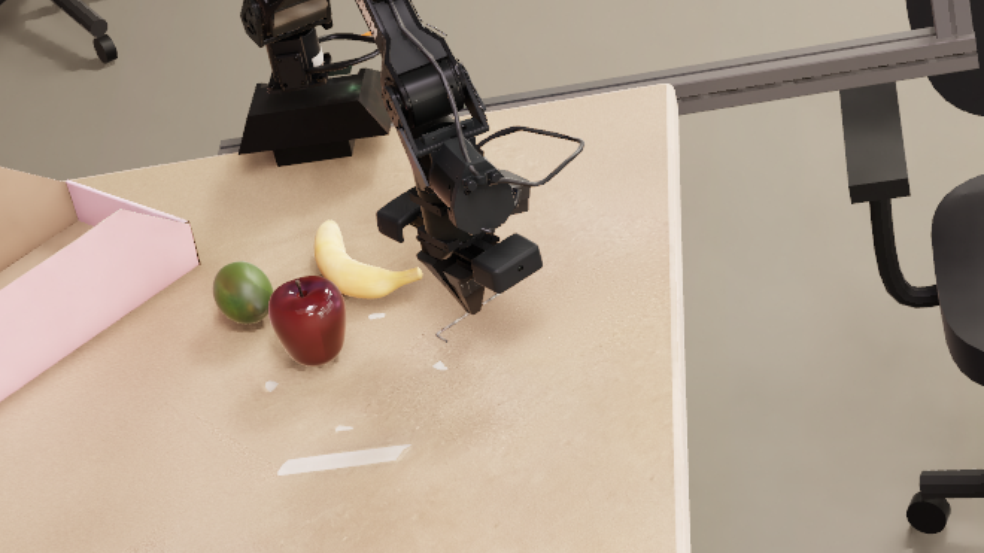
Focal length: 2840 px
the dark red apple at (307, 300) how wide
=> ~0.07 m
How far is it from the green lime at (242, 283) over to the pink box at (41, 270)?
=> ~0.20 m
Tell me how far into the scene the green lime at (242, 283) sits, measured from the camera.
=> ~2.83 m
